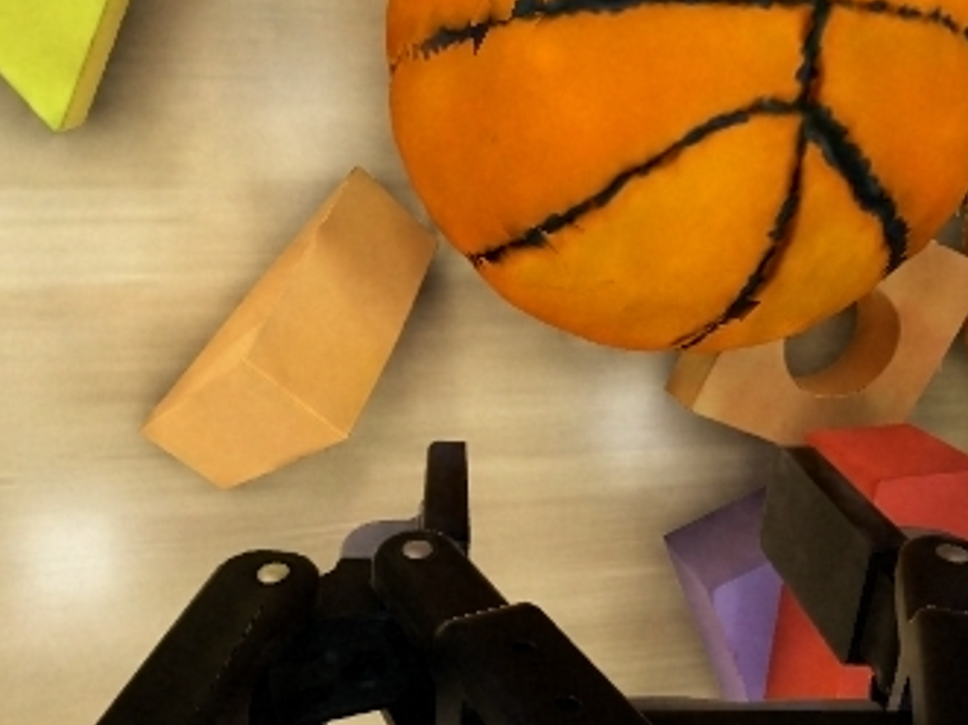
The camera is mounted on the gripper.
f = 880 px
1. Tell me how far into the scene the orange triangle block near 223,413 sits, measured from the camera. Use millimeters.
239 mm
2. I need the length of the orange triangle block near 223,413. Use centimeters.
10.0 cm
